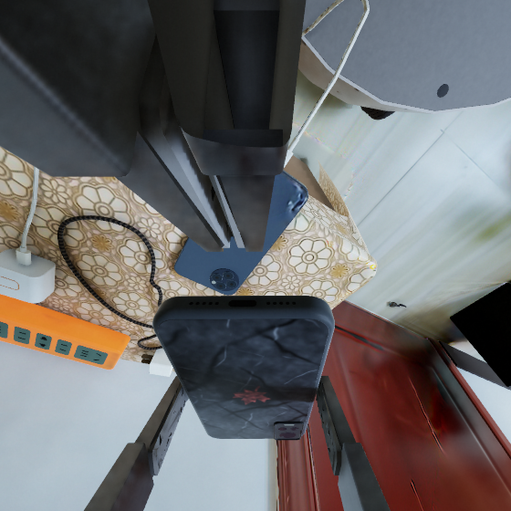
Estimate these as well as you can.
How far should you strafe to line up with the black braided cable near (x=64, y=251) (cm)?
left: 19.6 cm
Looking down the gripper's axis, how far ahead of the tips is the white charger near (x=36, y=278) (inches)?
3.8 in
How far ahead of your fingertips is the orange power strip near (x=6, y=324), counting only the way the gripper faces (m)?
0.115 m
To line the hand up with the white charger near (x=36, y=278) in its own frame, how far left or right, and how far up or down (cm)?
left: 21.6 cm, then up: 3.2 cm
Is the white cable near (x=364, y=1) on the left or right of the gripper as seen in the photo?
right
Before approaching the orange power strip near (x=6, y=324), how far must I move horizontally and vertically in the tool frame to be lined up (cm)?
left: 28.8 cm, then down: 3.0 cm
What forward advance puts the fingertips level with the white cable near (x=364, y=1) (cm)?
7.7 cm
